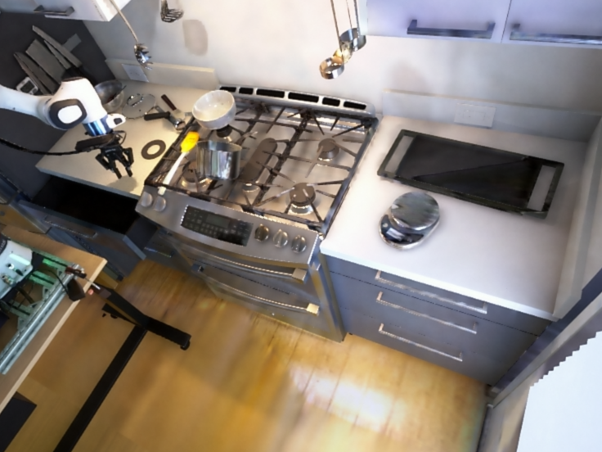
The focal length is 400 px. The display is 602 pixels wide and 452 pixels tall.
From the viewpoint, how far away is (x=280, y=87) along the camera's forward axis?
5.664 feet

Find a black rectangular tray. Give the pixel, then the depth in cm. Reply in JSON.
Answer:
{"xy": [512, 188], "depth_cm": 125.7}

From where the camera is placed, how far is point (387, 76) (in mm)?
1470

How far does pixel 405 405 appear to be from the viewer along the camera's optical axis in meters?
1.774

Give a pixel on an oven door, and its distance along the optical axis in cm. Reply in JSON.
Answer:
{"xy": [262, 299], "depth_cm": 171.9}

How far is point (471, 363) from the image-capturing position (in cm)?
159.5

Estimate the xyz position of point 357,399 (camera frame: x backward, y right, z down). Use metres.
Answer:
(-1.827, 0.262, 0.820)

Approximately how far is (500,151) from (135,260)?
2.140 meters

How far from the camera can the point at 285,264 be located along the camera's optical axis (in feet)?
4.298

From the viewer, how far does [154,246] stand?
2.156 meters

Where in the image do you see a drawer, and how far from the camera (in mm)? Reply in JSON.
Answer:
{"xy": [478, 331], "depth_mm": 1342}

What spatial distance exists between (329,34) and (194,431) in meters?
1.827

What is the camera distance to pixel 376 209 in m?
1.336

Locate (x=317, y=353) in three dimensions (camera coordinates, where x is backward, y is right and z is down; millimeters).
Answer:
(-1990, 83, 653)

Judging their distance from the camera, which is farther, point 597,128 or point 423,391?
point 423,391

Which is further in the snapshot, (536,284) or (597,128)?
(597,128)

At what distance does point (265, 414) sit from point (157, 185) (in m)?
1.177

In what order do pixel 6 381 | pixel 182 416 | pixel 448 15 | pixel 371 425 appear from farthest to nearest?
pixel 182 416
pixel 371 425
pixel 6 381
pixel 448 15

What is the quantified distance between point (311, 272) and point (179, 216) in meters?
0.532

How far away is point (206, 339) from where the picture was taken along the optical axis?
2149 millimetres
